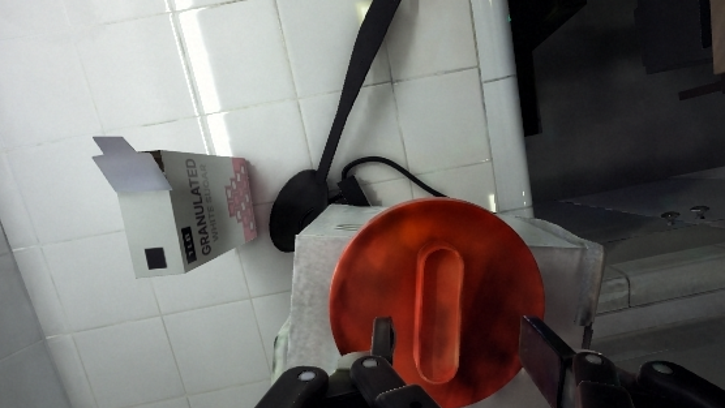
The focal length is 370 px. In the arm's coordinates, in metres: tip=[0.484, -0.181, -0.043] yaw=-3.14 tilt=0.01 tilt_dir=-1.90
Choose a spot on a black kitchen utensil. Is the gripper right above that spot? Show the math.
Black kitchen utensil: pixel (308, 196)
Going straight down, the gripper lands at: (444, 309)
Offset right in the picture ≈ -0.122 m
Offset up in the picture ≈ 0.041 m
Picture right, in the arm's axes = (cos(yaw), sin(yaw)) = (cos(-3.14), sin(-3.14)) = (-1.000, -0.002)
Picture up, in the arm's axes = (-sin(yaw), cos(yaw)) = (0.002, -1.000)
Move = offset right × picture right + offset up × picture up = -0.122 × (-1.000, -0.002) + 0.041 × (0.002, -1.000) = (0.122, -0.041) m
Goal = tip + move = (0.484, -0.181) + (0.122, -0.041) = (0.606, -0.222) m
Distance to move = √(0.122² + (-0.041)²) = 0.129 m
Lined up (within 0.02 m)? 0.129 ≥ 0.02, so no
